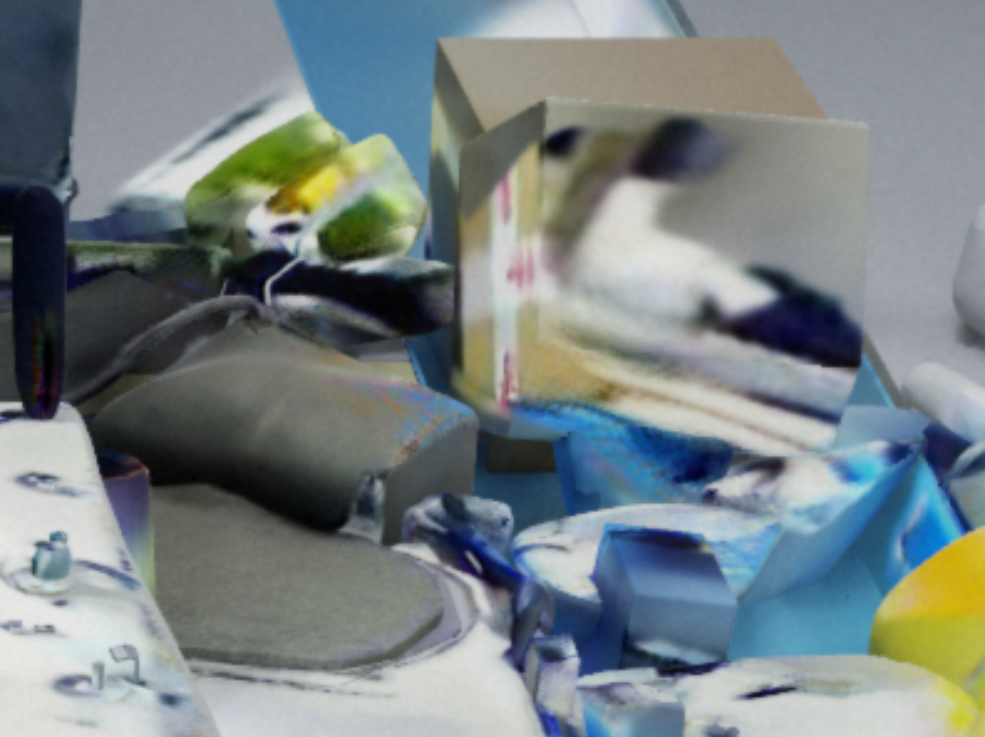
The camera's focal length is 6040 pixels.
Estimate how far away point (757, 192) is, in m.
3.964
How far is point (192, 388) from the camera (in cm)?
387.1
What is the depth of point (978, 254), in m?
4.216
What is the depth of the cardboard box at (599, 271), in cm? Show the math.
Actual size ≈ 28.4 cm
Edges: (457, 262), (863, 290)
Size in pixels = √((863 − 457)² + (290 − 262)²) = 407 px
Depth = focal length × actual size / size in pixels = 6040 × 28.4 / 407 = 421.5 cm
